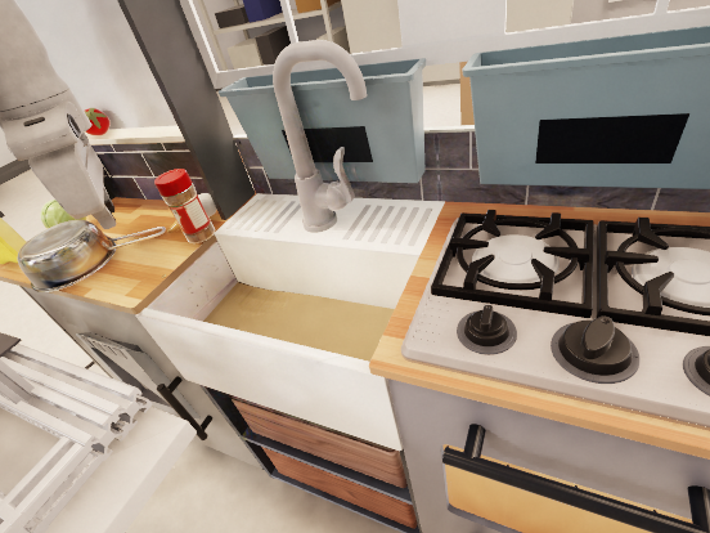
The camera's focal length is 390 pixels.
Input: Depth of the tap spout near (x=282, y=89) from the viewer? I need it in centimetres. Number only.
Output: 44.0
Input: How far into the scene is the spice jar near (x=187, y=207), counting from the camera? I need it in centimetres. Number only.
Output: 54.4
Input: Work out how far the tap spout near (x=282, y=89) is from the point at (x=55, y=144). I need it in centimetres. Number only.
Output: 25.6
